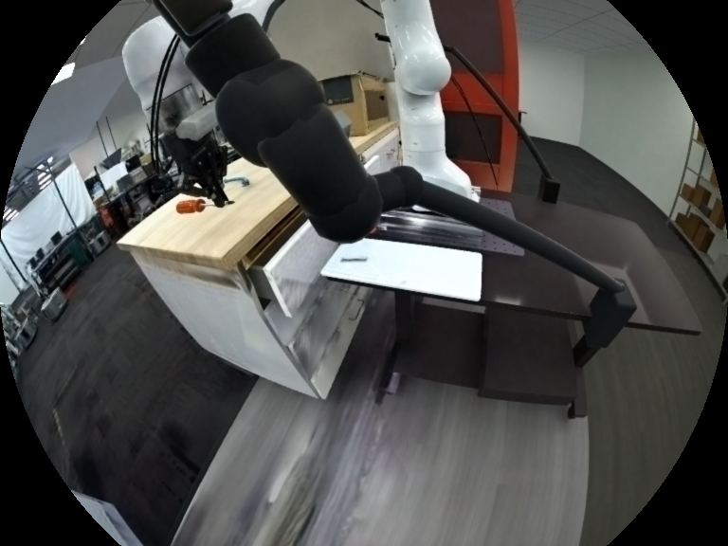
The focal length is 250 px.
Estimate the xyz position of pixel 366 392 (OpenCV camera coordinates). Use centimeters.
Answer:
(1.1, 53.3, 103.3)

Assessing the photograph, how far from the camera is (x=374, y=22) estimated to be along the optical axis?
3.504ft

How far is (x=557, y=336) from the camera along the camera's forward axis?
2.793 ft

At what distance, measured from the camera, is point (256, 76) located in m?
0.116

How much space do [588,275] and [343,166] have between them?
37.6 centimetres

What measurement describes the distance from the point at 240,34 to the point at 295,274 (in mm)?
473

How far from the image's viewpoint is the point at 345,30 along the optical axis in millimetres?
1152

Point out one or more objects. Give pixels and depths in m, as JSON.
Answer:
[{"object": "white rectangular board", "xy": [396, 257], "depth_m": 0.556}, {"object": "drawer", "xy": [331, 307], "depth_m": 0.886}]

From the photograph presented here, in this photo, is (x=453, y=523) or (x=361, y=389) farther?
(x=361, y=389)

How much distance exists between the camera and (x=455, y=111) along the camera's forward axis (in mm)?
1450

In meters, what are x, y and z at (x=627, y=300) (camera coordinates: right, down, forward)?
(0.471, 0.050, 0.271)

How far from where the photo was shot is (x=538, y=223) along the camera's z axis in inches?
24.58

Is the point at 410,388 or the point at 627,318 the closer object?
the point at 627,318

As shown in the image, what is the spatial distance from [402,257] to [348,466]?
2.752 feet

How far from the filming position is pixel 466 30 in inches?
39.68

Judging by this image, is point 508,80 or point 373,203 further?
point 508,80

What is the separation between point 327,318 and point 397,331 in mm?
336

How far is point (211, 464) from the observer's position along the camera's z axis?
0.768 meters
